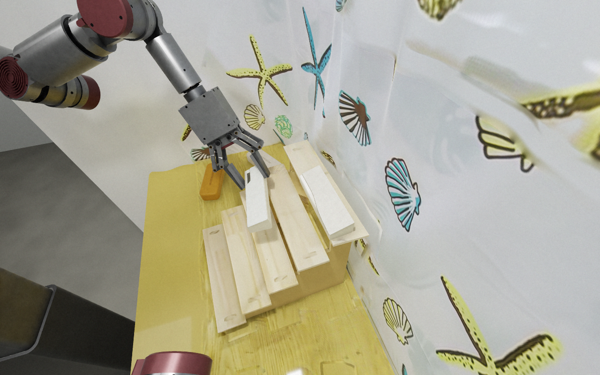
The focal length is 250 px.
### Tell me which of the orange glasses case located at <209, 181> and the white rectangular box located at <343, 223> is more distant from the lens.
the orange glasses case

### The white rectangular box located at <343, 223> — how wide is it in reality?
approximately 56 mm

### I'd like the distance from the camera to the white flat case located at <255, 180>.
approximately 565 mm

